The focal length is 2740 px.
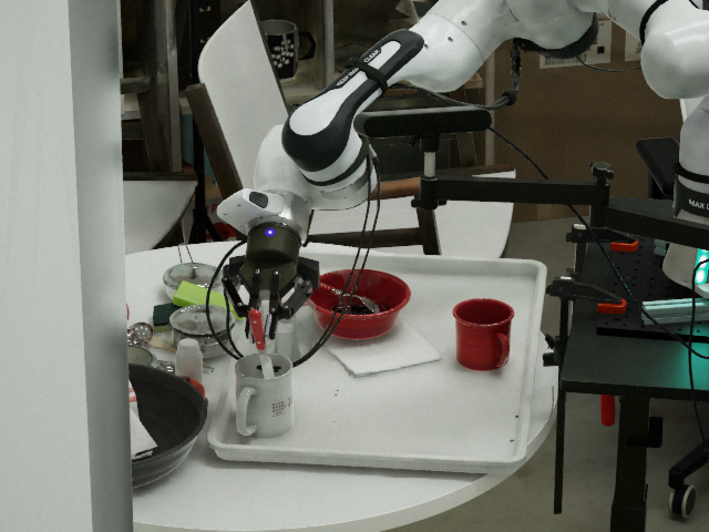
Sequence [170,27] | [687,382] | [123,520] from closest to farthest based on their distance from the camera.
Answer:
[123,520]
[687,382]
[170,27]

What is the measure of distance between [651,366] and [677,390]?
0.069 meters

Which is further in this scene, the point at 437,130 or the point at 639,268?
the point at 639,268

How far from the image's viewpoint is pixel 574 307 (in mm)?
4074

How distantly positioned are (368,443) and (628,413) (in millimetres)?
399

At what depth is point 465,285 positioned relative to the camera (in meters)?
4.319

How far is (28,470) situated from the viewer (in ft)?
6.357

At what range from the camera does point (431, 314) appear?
13.870 feet

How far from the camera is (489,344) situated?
4.034 m

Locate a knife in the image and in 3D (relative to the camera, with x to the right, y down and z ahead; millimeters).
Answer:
[257, 330], at (-133, 89, 3767)

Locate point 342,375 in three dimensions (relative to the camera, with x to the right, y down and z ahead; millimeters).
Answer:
(-17, 161, 4047)

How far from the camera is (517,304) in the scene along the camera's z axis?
13.971 feet

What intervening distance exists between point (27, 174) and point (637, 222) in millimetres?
1591

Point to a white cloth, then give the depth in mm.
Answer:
[361,353], 4101 mm

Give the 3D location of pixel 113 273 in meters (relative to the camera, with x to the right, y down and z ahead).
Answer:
(-0.170, 0.005, 1.937)

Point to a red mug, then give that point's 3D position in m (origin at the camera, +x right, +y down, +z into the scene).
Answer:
(476, 329), at (0.180, 0.094, 4.024)

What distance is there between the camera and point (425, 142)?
334.7 cm

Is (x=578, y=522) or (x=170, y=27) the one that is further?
(x=170, y=27)

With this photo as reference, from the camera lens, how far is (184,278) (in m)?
4.276

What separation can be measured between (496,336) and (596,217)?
0.697m
